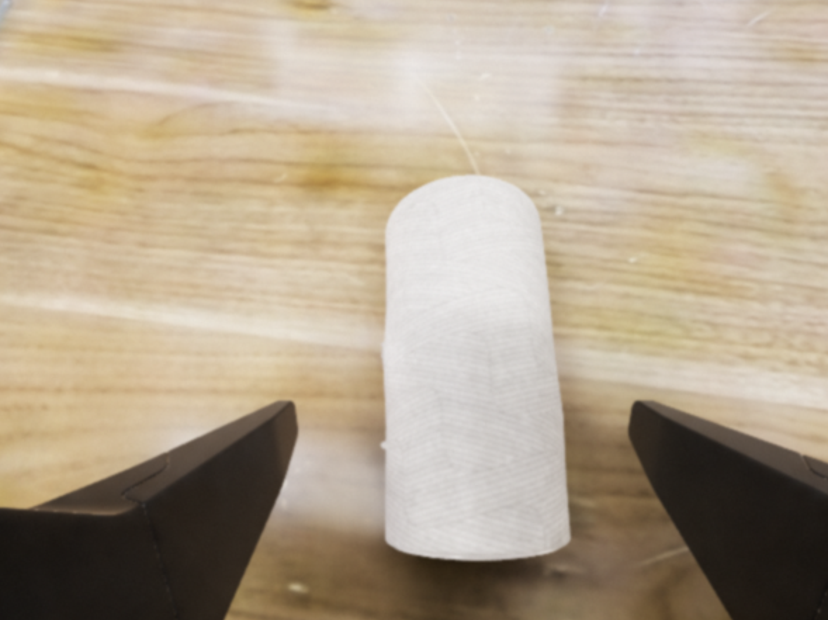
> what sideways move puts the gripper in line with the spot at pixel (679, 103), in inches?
Right by 3.8 in
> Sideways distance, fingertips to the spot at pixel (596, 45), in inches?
Right by 2.6 in
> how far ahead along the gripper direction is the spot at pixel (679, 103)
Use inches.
About 4.3 in
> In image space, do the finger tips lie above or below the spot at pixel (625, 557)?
Above
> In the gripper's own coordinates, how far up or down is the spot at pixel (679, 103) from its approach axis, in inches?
Up by 3.6 in
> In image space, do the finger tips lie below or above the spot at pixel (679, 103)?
Below
